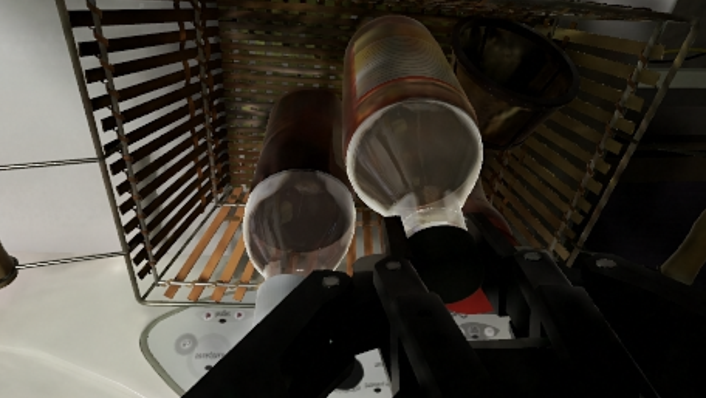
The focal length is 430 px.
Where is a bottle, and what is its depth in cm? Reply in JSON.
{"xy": [432, 152], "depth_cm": 17.8}
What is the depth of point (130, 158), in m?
0.27
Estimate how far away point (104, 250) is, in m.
0.42
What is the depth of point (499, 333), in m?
0.41
